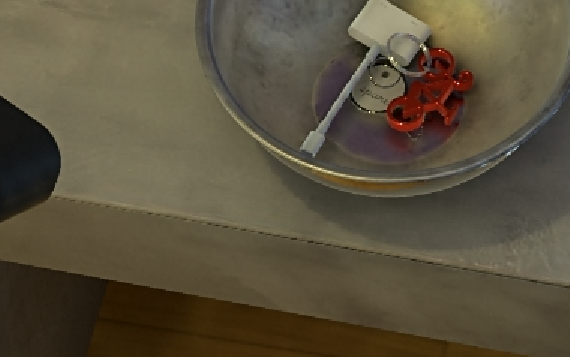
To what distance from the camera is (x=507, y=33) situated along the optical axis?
4.332ft

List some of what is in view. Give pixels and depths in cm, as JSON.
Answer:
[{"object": "white adapter", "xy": [372, 30], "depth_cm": 132.5}]

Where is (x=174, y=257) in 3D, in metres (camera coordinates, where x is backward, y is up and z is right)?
(-1.327, -0.042, -0.059)

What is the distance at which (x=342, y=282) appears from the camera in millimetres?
1310

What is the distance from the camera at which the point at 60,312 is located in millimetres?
1972

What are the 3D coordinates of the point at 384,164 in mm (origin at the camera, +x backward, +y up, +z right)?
(-1300, 7, 52)

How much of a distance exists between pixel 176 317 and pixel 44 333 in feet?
0.704

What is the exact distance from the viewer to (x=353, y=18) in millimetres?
1344

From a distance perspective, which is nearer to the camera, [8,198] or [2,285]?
[8,198]

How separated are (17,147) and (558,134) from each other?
0.588 metres

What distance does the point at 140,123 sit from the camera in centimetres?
131.9

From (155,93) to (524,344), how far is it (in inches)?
9.34

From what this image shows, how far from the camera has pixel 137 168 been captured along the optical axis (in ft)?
4.277

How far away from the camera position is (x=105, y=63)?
4.396 feet

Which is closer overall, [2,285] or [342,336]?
[2,285]

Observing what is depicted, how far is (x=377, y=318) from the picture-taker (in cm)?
133.7

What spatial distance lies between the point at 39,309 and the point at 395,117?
2.117 ft

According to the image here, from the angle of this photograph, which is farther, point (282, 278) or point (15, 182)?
point (282, 278)
